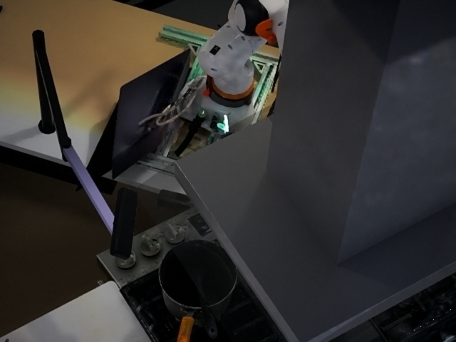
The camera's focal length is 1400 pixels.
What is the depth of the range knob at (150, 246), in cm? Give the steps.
Physical size ≈ 5.4 cm
Edge pixels: (141, 241), (158, 251)
Size in the image = √((158 - 141)² + (251 - 241)²) = 20 px
Depth = focal length · physical size / size in the image = 1400 · 5.4 / 20 = 378.0 cm
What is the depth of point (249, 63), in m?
3.837
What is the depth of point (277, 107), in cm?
268.5
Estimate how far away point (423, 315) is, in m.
3.560
